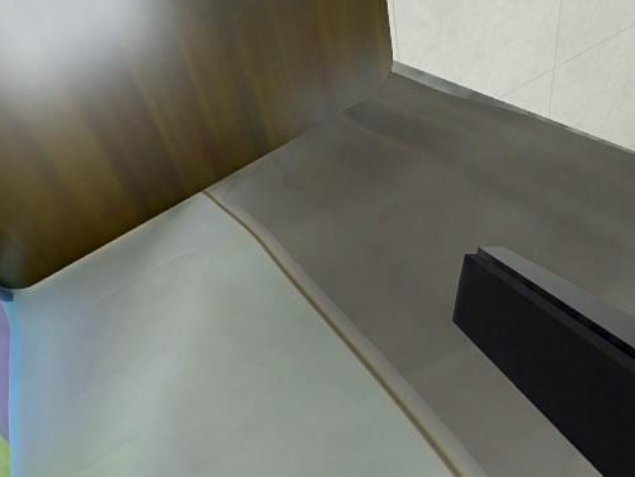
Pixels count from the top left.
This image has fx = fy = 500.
Can you tell me which is farther away, the surface at (510, 365) or the surface at (153, 197)?
Answer:
the surface at (153, 197)
Of the surface at (244, 36) and the surface at (21, 58), is the latter farther from the camera? (Y/N)
Answer:
N
The surface at (21, 58) from the surface at (153, 197), distance?
Answer:
24.1cm
For the log: distance between the surface at (156, 194) and the surface at (597, 391)?
Answer:
64.9cm
Camera distance of the surface at (156, 194)?
Answer:
65.2cm
